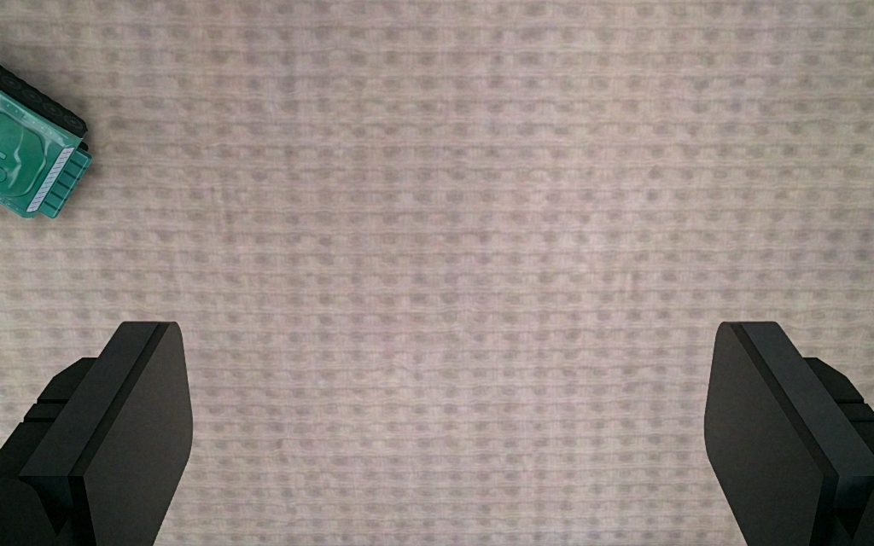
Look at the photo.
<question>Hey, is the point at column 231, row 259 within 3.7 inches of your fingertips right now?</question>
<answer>No.</answer>
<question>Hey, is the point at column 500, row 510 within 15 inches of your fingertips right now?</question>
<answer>Yes.</answer>
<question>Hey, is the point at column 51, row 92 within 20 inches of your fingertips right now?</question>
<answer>Yes.</answer>
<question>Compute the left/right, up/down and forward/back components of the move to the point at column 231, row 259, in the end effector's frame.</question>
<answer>3.0 inches left, 2.6 inches down and 7.5 inches forward.</answer>
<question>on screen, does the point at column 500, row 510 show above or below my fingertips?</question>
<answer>Below.</answer>
